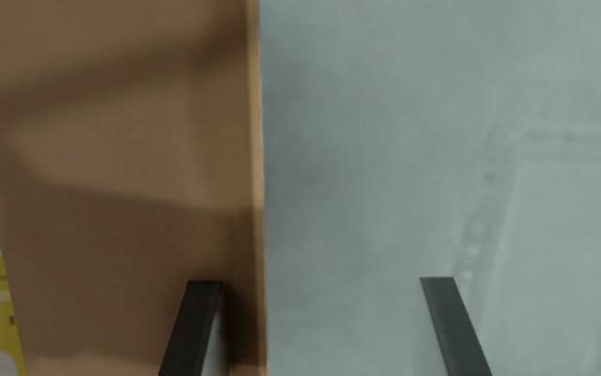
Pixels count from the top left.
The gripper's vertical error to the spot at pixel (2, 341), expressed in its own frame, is thirty-nine millimetres down.
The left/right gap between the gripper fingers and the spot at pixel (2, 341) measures eighty-nine millimetres left.
